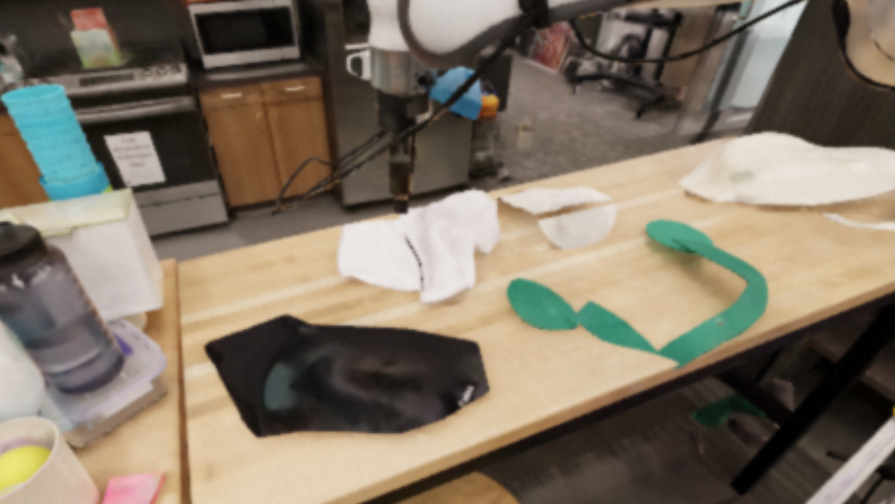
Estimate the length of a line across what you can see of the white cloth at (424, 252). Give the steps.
Real span ≈ 32.1 cm
Edges: (341, 277), (498, 232)
Apparent span = √((498 - 341)² + (277 - 232)²) = 163 px
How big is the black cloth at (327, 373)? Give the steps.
Real span ≈ 39.1 cm
Edges: (219, 377), (485, 369)
Apparent span = √((485 - 219)² + (377 - 369)²) = 266 px
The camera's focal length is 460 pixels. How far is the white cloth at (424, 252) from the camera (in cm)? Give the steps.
Distance from the camera = focal length × real span / apparent span = 460 × 32.1 / 163 = 90.6 cm
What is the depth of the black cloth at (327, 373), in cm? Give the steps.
Distance from the camera = focal length × real span / apparent span = 460 × 39.1 / 266 = 67.6 cm
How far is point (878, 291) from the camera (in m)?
0.804
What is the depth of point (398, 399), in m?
0.623
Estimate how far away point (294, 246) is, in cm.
95.6
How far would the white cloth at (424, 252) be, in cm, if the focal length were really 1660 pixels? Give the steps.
Distance from the camera = focal length × real span / apparent span = 1660 × 32.1 / 163 = 326.9 cm
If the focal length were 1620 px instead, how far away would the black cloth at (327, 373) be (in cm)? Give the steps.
Distance from the camera = focal length × real span / apparent span = 1620 × 39.1 / 266 = 238.1 cm
